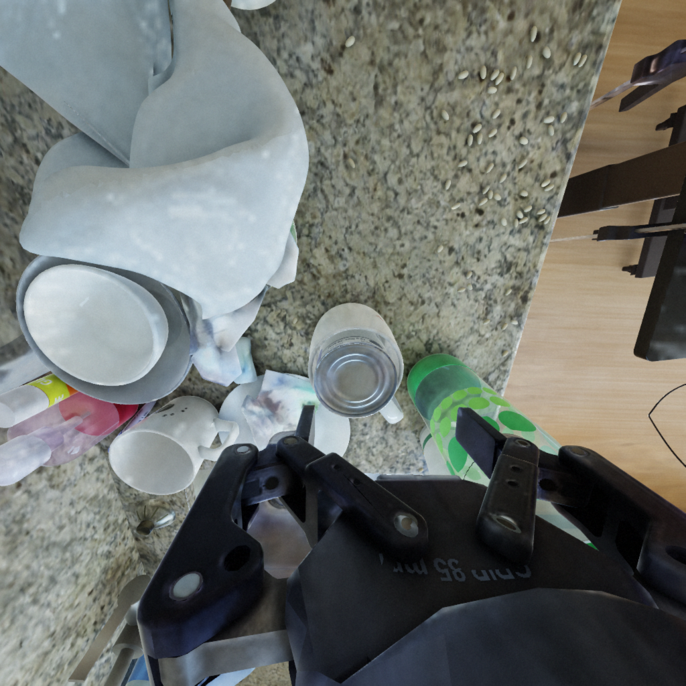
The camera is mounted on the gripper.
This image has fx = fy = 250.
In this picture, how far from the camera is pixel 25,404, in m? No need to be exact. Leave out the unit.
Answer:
0.24
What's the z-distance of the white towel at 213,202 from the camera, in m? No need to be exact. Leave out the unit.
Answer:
0.14
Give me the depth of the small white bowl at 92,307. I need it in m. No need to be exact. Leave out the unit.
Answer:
0.29
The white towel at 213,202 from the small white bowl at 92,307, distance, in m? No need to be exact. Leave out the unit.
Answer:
0.26
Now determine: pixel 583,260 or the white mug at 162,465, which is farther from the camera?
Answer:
pixel 583,260
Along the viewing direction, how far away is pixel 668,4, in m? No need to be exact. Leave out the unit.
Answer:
0.86
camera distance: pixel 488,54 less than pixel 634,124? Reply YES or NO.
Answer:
YES.
